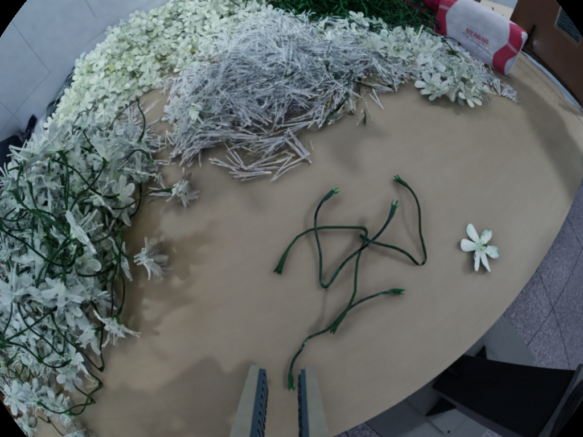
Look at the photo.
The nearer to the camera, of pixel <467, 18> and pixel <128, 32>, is pixel <467, 18>.
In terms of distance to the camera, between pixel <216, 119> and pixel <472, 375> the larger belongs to pixel <472, 375>.
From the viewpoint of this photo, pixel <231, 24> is 264 millimetres away.
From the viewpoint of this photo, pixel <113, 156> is 157 millimetres away.
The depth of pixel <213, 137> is 186 millimetres.
